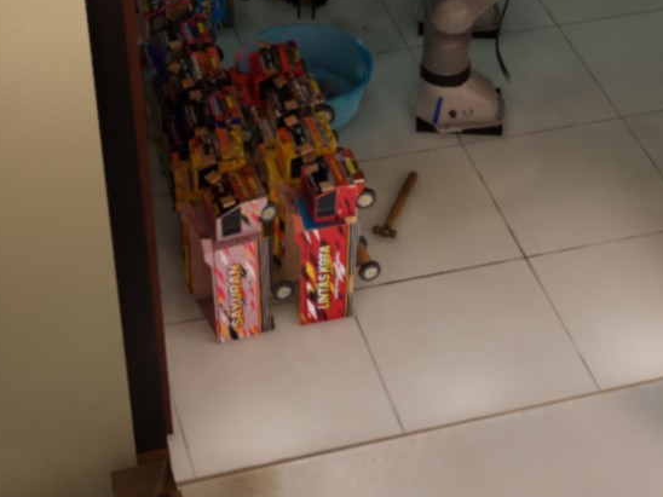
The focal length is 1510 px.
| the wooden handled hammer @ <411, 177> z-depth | 3.40 m. |
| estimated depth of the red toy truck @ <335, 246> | 2.95 m. |
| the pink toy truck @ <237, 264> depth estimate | 2.90 m. |
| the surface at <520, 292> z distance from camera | 3.16 m. |
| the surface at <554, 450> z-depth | 2.85 m. |
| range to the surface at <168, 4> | 3.32 m. |
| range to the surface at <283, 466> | 2.81 m. |
